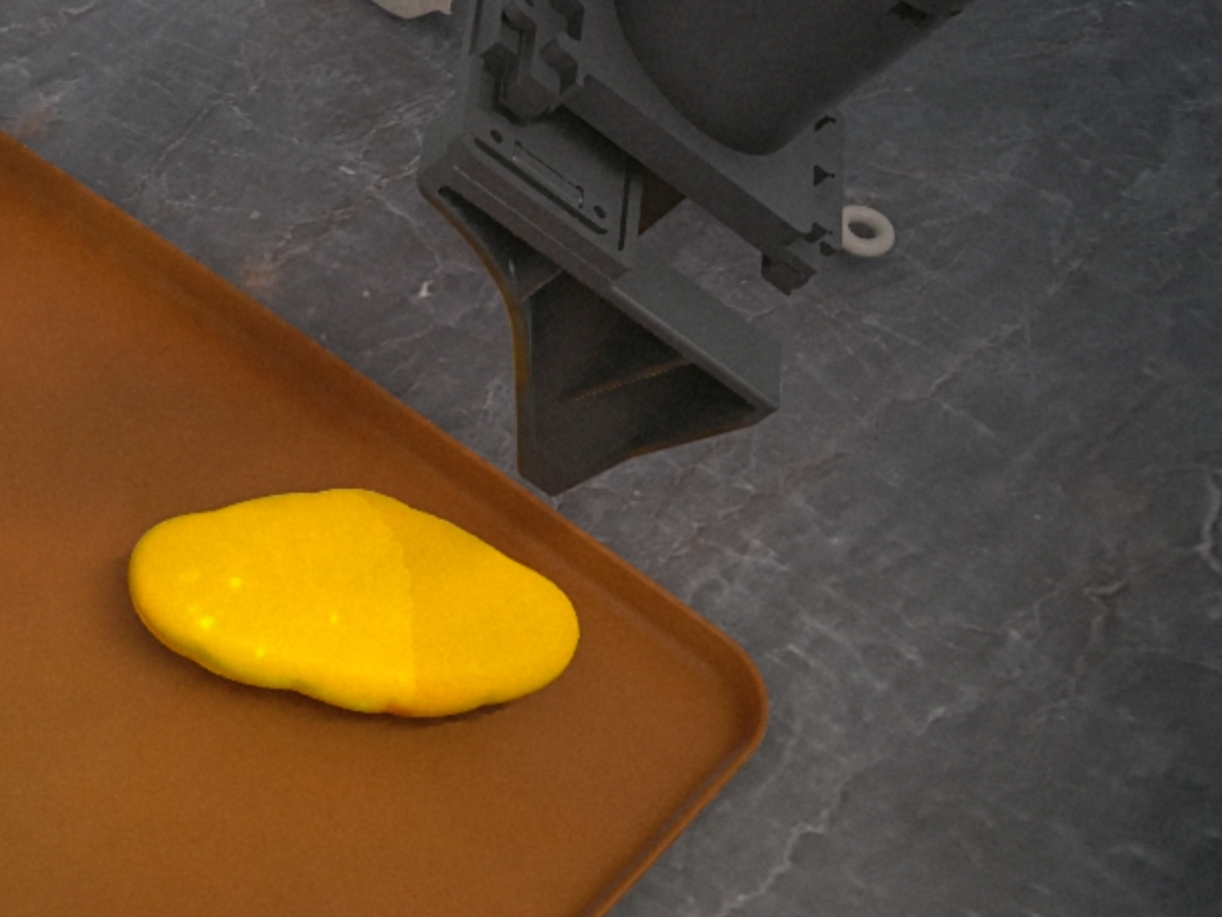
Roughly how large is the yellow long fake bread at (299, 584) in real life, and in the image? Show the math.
Actual size ~ 12.4 cm
Edges: (137, 544), (573, 653)
Size in the image = sqrt((573 - 137)**2 + (653 - 544)**2) = 449 px
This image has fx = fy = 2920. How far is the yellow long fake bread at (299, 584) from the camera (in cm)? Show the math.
Depth = focal length * actual size / size in the image = 2920 * 12.4 / 449 = 80.6 cm
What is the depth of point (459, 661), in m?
0.80
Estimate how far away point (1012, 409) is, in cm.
94.9
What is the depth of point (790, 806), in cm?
82.7
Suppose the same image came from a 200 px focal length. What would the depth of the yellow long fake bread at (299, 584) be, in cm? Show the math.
Depth = focal length * actual size / size in the image = 200 * 12.4 / 449 = 5.5 cm
